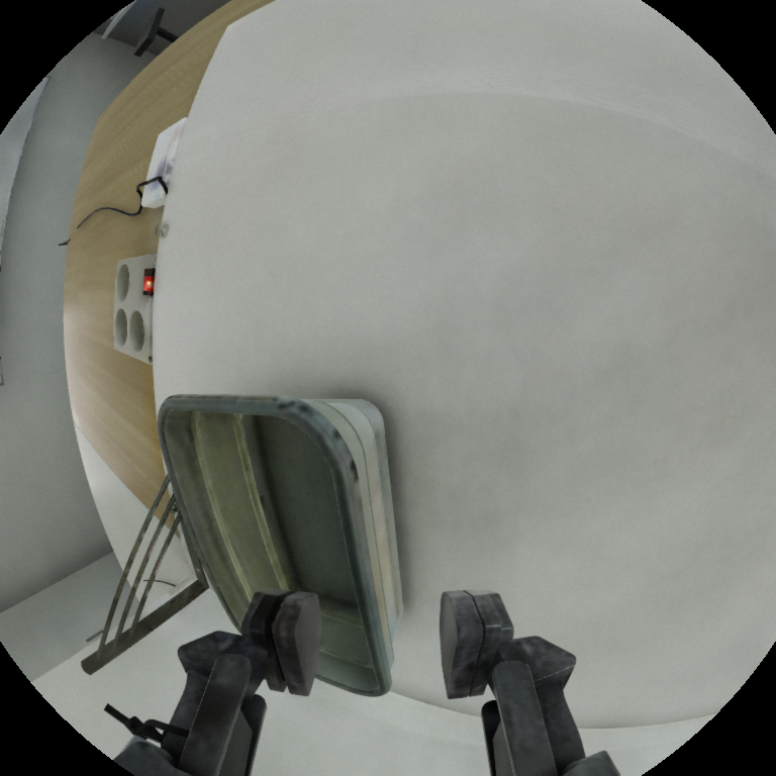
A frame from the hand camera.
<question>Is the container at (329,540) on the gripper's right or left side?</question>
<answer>left</answer>
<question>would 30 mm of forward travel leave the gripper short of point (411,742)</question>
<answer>Yes</answer>
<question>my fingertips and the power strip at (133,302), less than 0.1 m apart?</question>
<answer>No</answer>
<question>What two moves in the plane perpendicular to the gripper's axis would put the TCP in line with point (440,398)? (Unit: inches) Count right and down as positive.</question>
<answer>[+1.0, -3.0]</answer>
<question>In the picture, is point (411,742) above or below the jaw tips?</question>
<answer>Below</answer>
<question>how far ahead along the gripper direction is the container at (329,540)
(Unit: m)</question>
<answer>0.077</answer>
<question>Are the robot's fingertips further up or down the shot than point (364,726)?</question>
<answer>Up</answer>
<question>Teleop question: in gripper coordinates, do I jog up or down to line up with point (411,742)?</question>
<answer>down</answer>
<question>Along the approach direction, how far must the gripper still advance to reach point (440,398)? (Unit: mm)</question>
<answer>38</answer>
